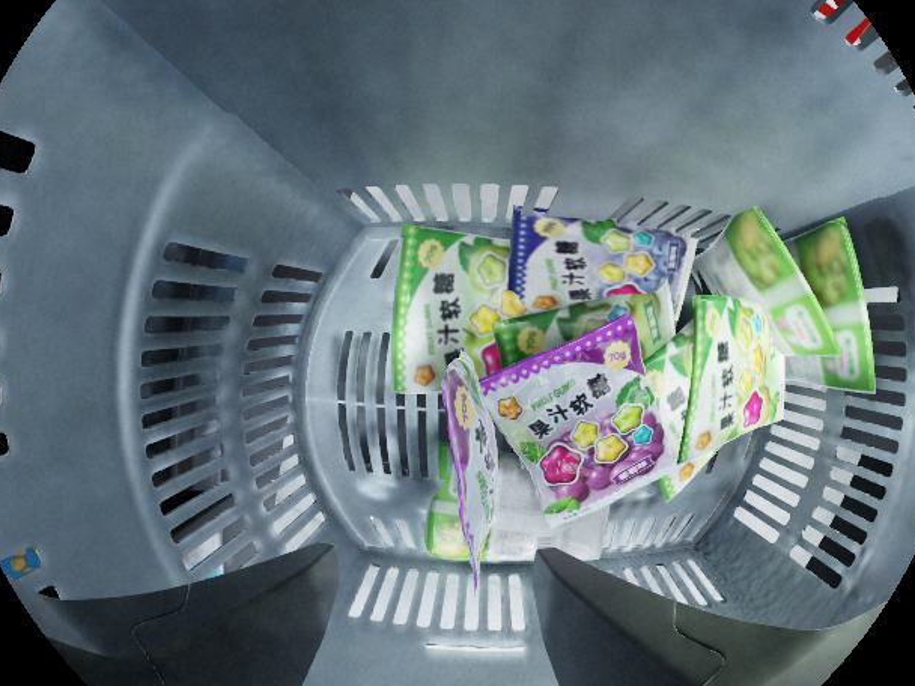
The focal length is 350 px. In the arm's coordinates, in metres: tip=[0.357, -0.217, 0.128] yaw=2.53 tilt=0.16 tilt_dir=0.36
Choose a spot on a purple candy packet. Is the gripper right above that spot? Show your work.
Purple candy packet: pixel (589, 397)
Going straight down, the gripper lands at: (457, 464)
Offset right in the picture ≈ 0.072 m
Offset up in the picture ≈ 0.003 m
Picture right, in the arm's axes = (cos(yaw), sin(yaw)) = (cos(2.53), sin(2.53)) = (-0.819, 0.574)
Picture up, in the arm's axes = (-sin(yaw), cos(yaw)) = (-0.574, -0.819)
Move = offset right * picture right + offset up * picture up = 0.072 * (-0.819, 0.574) + 0.003 * (-0.574, -0.819) = (-0.061, 0.039) m
New position = tip + move = (0.357, -0.217) + (-0.061, 0.039) = (0.296, -0.178) m
Distance to move = sqrt((-0.061)^2 + 0.039^2) = 0.072 m
Lined up (within 0.02 m)? 0.072 >= 0.02, so no
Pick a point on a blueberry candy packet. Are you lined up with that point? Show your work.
Blueberry candy packet: pixel (580, 248)
Going straight down, the gripper lands at: (457, 464)
Offset right in the picture ≈ 0.070 m
Offset up in the picture ≈ 0.094 m
Picture right, in the arm's axes = (cos(yaw), sin(yaw)) = (cos(2.53), sin(2.53)) = (-0.819, 0.574)
Picture up, in the arm's axes = (-sin(yaw), cos(yaw)) = (-0.574, -0.819)
Move = offset right * picture right + offset up * picture up = 0.070 * (-0.819, 0.574) + 0.094 * (-0.574, -0.819) = (-0.111, -0.037) m
New position = tip + move = (0.357, -0.217) + (-0.111, -0.037) = (0.246, -0.254) m
Distance to move = sqrt((-0.111)^2 + (-0.037)^2) = 0.117 m
Lined up (within 0.02 m)? 0.117 >= 0.02, so no
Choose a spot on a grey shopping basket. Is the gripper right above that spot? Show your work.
Grey shopping basket: pixel (178, 149)
Going straight down, the gripper lands at: (457, 464)
Offset right in the picture ≈ -0.100 m
Offset up in the picture ≈ 0.116 m
Picture right, in the arm's axes = (cos(yaw), sin(yaw)) = (cos(2.53), sin(2.53)) = (-0.819, 0.574)
Picture up, in the arm's axes = (-sin(yaw), cos(yaw)) = (-0.574, -0.819)
Move = offset right * picture right + offset up * picture up = -0.100 * (-0.819, 0.574) + 0.116 * (-0.574, -0.819) = (0.015, -0.152) m
New position = tip + move = (0.357, -0.217) + (0.015, -0.152) = (0.372, -0.369) m
Distance to move = sqrt(0.015^2 + (-0.152)^2) = 0.153 m
Lined up (within 0.02 m)? 0.153 >= 0.02, so no
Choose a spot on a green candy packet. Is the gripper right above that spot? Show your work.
Green candy packet: pixel (724, 400)
Going straight down, the gripper lands at: (457, 464)
Offset right in the picture ≈ 0.177 m
Offset up in the picture ≈ -0.005 m (measured in the arm's xy plane; from this camera angle, the point appears above the landing spot)
Picture right, in the arm's axes = (cos(yaw), sin(yaw)) = (cos(2.53), sin(2.53)) = (-0.819, 0.574)
Picture up, in the arm's axes = (-sin(yaw), cos(yaw)) = (-0.574, -0.819)
Move = offset right * picture right + offset up * picture up = 0.177 * (-0.819, 0.574) + (-0.005) * (-0.574, -0.819) = (-0.142, 0.106) m
New position = tip + move = (0.357, -0.217) + (-0.142, 0.106) = (0.215, -0.111) m
Distance to move = sqrt((-0.142)^2 + 0.106^2) = 0.177 m
Lined up (within 0.02 m)? 0.177 >= 0.02, so no
